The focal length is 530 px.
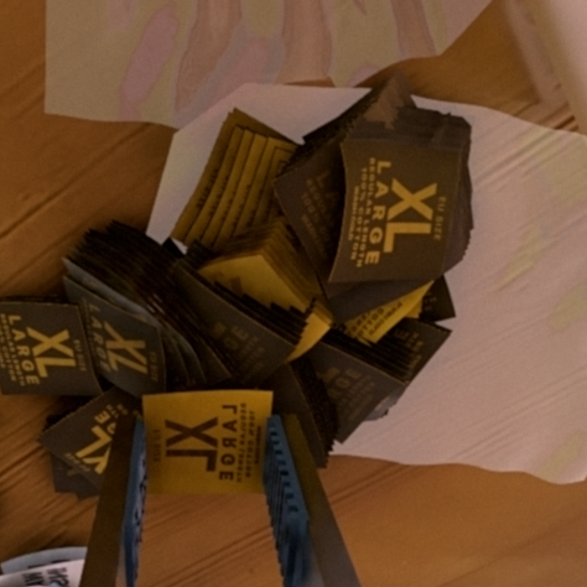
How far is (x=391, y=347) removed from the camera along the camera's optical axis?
0.634ft

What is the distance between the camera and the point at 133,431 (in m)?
0.146

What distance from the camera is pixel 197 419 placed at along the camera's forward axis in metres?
0.156

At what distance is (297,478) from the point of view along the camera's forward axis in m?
0.139

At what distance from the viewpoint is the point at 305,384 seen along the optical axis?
18.0 cm

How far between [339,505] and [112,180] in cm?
16.8

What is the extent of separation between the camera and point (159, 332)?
0.154 meters

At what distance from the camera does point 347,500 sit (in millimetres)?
239

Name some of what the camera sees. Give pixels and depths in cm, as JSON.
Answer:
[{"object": "yellow label", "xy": [198, 460], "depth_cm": 16.2}]

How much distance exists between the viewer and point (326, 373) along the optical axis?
0.189 m

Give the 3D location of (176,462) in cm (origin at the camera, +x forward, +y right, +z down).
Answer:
(16.1, -3.8, 5.3)

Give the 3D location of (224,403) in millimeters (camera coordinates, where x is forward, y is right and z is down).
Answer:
(156, -23, 33)
